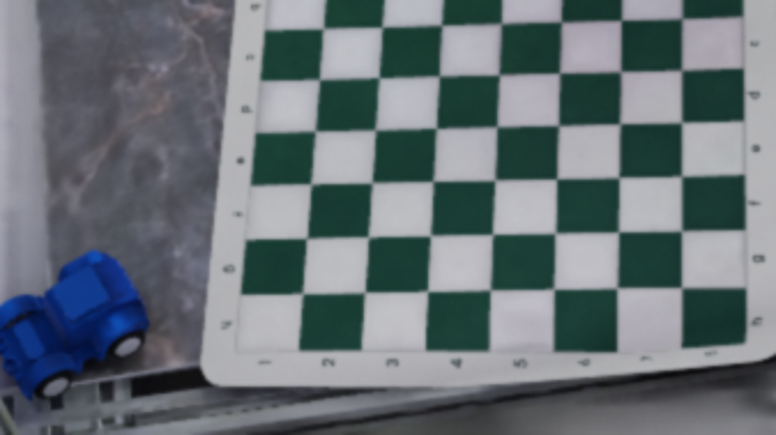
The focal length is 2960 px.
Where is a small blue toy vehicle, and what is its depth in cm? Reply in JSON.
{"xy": [47, 325], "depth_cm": 172.7}
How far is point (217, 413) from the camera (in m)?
1.736
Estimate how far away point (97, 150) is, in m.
1.813
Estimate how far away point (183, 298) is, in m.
1.751
